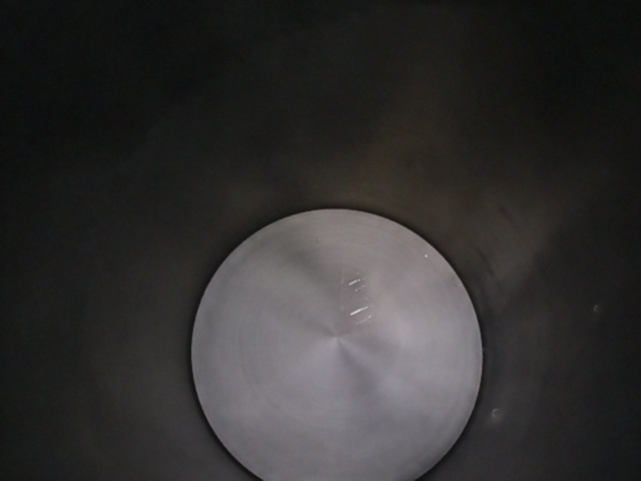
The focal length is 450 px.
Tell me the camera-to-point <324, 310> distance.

9.3 cm.

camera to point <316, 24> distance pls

6.2 cm.

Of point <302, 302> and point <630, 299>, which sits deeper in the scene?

Point <302, 302>.

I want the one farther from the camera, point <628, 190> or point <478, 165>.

Point <478, 165>.

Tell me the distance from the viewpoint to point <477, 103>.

6.6 cm.

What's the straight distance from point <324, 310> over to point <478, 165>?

4.2 cm.

